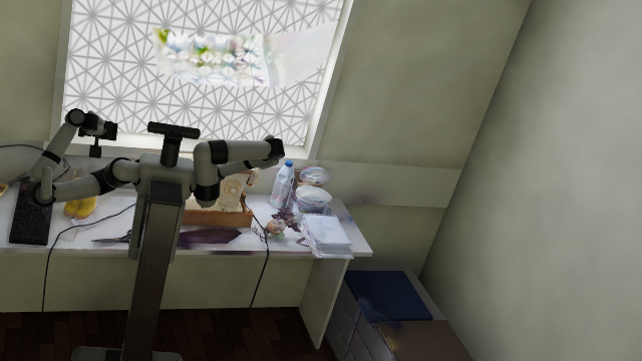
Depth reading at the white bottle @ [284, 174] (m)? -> ~3.43 m.
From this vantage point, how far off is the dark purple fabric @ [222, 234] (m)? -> ~3.18 m.
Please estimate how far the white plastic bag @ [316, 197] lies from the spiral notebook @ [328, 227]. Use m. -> ~0.16 m.
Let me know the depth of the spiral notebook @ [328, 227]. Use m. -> ~3.36 m.
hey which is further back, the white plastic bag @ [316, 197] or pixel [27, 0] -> The white plastic bag @ [316, 197].
